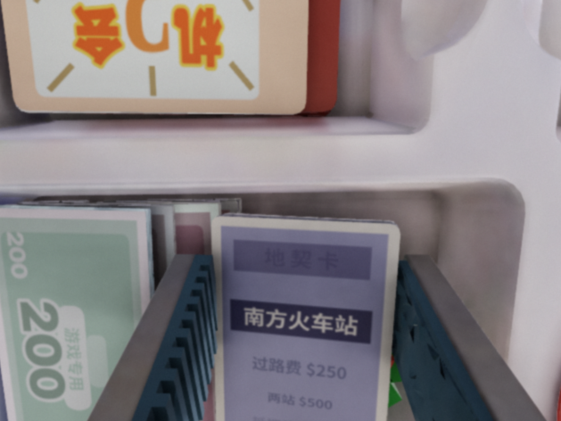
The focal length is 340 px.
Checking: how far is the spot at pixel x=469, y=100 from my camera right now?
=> 7.0 centimeters.
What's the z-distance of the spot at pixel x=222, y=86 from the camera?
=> 8.0 centimeters.
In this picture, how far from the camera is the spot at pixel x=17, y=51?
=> 7.9 centimeters.
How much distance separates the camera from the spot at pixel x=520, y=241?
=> 7.6 centimeters.
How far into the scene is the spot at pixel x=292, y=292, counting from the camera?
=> 8.0 centimeters.
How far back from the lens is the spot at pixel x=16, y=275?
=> 8.5 centimeters.
